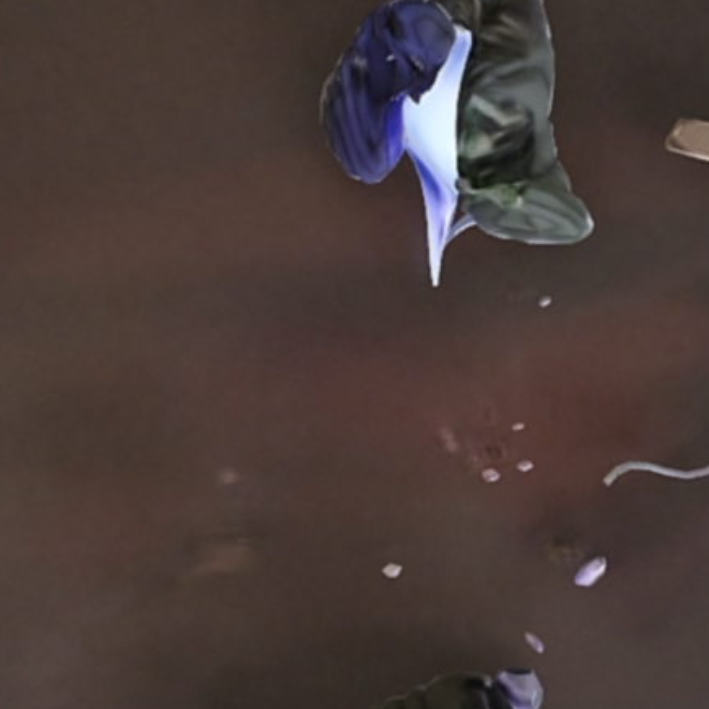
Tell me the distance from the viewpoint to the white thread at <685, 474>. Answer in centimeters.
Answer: That's 19.4 centimeters.
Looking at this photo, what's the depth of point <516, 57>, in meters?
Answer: 0.179 meters or so.
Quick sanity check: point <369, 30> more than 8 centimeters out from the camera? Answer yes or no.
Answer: Yes
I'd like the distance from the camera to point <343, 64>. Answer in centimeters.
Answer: Looks like 17.6 centimeters.
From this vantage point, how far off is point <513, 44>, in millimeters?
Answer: Estimated at 180 millimeters.
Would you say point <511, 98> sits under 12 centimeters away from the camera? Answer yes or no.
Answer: No
